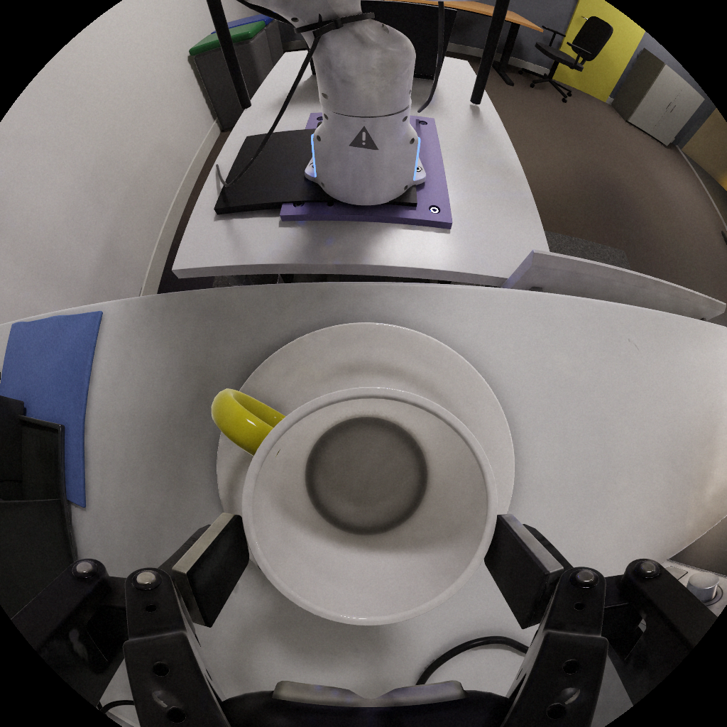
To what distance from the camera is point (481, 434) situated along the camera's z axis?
175mm

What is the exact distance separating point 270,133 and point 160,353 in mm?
274

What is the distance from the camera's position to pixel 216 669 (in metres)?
0.141

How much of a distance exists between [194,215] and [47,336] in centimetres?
30.6

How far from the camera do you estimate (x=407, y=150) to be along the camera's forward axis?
1.055 feet

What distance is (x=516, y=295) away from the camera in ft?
0.700

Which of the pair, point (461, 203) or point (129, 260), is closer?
point (461, 203)

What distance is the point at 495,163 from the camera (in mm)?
443

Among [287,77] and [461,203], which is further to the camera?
[287,77]

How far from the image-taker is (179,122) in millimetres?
1065

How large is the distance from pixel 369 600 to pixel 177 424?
181 millimetres

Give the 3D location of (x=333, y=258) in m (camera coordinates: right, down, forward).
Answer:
(-0.040, -0.140, 0.386)

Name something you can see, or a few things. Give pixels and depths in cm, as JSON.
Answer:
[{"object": "black power cable", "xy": [441, 661], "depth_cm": 13.9}, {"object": "white mug", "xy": [325, 473], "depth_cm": 17.2}, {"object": "blue cloth", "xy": [62, 365], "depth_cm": 19.8}]

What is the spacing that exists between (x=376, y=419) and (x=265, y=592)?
153mm

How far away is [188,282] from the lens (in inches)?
47.98

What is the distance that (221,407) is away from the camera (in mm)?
102

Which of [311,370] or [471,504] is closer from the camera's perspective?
[471,504]

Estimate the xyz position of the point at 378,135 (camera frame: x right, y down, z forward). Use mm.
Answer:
(18, -265, 279)
